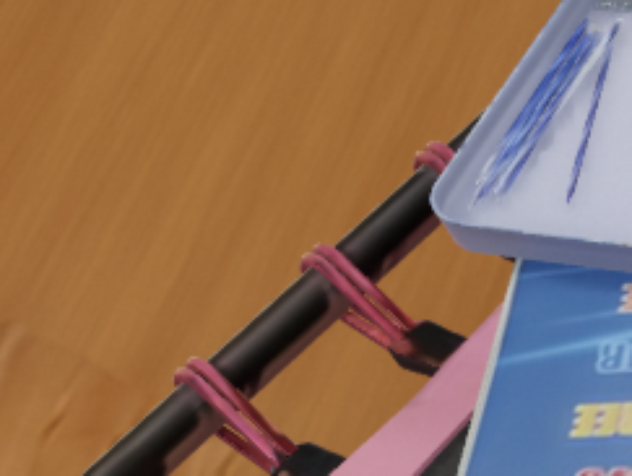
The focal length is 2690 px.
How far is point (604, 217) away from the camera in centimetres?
106.0

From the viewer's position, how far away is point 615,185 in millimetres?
1073

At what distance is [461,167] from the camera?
1.091 metres

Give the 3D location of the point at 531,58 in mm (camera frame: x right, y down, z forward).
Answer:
(91, -76, 1135)

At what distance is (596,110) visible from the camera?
1.116 metres

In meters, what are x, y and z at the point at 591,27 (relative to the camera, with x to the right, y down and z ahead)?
(0.119, -0.091, 1.159)

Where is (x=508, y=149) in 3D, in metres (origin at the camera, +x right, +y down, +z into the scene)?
(0.080, -0.037, 1.108)

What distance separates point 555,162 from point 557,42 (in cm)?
7.6

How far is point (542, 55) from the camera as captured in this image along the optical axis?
1.141m

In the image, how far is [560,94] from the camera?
1.127 metres

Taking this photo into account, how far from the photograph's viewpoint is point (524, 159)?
1099mm

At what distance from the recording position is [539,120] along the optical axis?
1121mm

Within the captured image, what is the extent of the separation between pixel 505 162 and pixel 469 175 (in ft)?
0.056

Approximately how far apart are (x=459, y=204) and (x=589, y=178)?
54 millimetres

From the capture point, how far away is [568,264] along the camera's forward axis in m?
1.046
